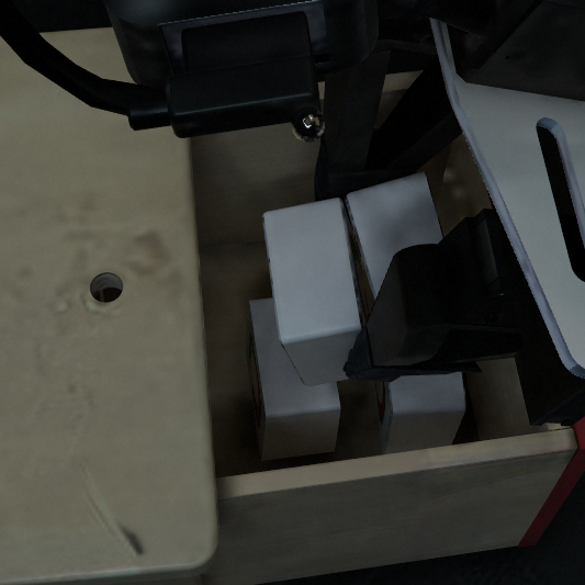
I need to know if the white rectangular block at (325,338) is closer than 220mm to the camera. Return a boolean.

False

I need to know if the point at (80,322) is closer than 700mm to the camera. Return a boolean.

True

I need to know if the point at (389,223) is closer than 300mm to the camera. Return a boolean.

False

